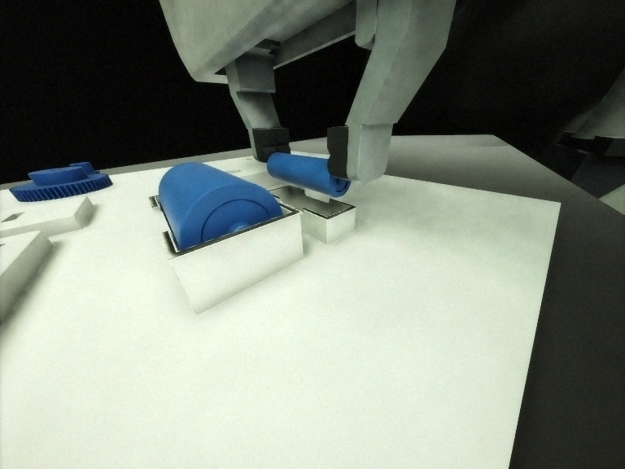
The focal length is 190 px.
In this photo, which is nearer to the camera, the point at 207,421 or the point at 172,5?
the point at 207,421

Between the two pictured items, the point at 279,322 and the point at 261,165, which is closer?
the point at 279,322

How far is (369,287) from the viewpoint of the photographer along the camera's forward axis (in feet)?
0.201

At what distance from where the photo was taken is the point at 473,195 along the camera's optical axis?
12.9 cm

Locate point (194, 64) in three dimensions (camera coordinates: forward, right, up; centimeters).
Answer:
(10.9, -6.7, 9.7)

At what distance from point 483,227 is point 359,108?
0.084m

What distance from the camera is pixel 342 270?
69 mm

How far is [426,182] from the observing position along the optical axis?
0.521 feet

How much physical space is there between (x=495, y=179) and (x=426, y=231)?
158mm

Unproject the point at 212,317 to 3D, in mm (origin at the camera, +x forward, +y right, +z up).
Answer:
(54, -28, -23)

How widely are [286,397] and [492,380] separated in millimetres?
41

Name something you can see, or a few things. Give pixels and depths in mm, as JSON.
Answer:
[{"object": "large blue disc", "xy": [44, 186], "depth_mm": 165}, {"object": "small blue cylinder", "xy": [285, 164], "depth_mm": 95}]

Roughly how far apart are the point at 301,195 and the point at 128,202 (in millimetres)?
141

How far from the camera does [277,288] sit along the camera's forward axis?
6.2 cm

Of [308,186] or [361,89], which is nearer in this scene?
[361,89]

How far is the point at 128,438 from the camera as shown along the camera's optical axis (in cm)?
3.3

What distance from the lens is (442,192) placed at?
13.6cm

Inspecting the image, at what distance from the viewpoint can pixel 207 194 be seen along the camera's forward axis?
50 mm
